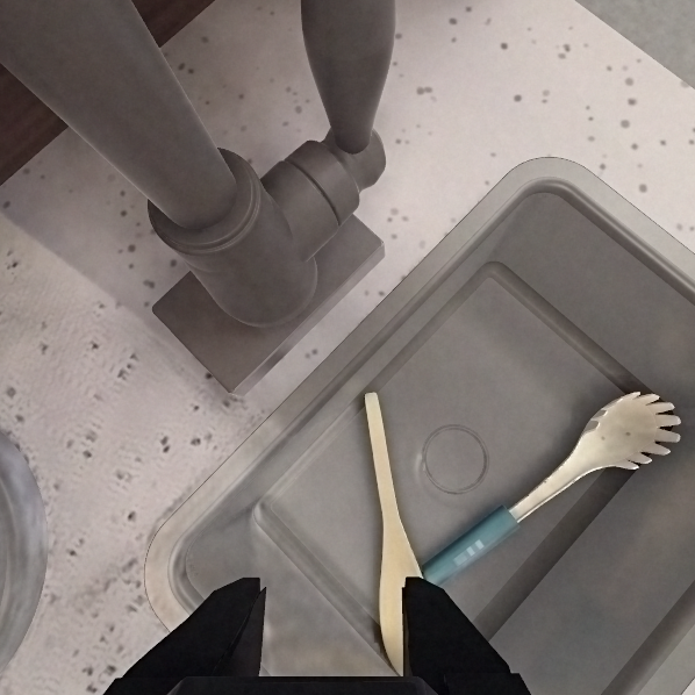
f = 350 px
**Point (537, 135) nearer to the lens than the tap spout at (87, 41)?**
no

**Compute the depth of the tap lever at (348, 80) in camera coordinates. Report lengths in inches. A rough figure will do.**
It's about 3 in away.

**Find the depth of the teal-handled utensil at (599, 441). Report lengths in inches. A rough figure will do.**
Depth: 8 in.

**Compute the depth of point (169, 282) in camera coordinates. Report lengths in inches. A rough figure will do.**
About 6 in.

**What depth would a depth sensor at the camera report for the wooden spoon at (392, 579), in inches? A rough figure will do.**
Estimated at 8 in.

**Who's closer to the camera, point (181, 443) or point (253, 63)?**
It looks like point (181, 443) is nearer.

